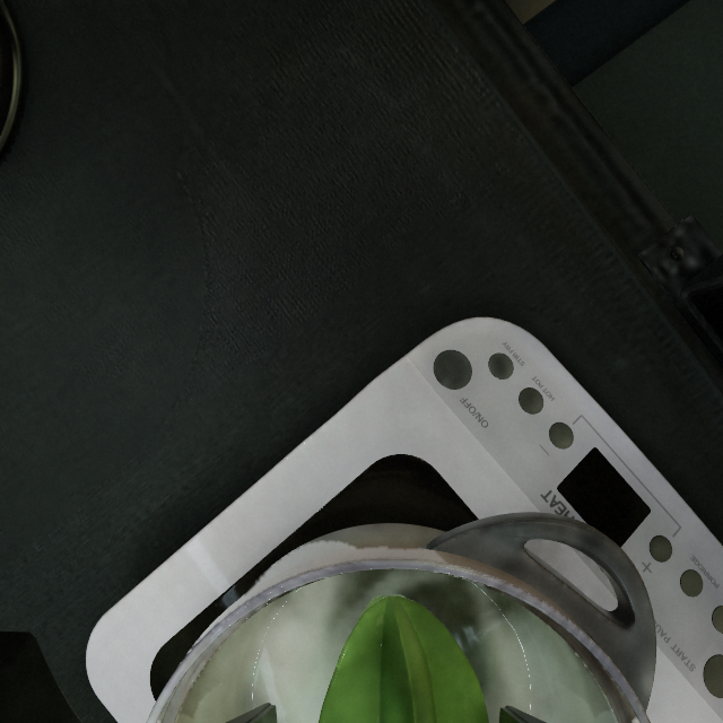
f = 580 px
Question: I need to know if pixel (x=475, y=423) is closer than 0.1 m to the camera.
Answer: No.

Question: Between pixel (x=58, y=251) and pixel (x=343, y=490), how far is it (meters)?
Answer: 0.143

Question: camera to pixel (x=381, y=136) distance pls
(in meters)
Answer: 0.217

Question: Which lies at a shorter distance from the camera: pixel (x=58, y=251) or pixel (x=618, y=638)?
Answer: pixel (x=618, y=638)

Question: From the camera, how far is pixel (x=343, y=490) (meters)?
Answer: 0.180

Question: How far would I have to move to get from pixel (x=475, y=423) to pixel (x=404, y=591) in a straight line (meters)?
Answer: 0.056

Question: What's the distance to pixel (x=404, y=591) from the camera position (meters)?
Answer: 0.175

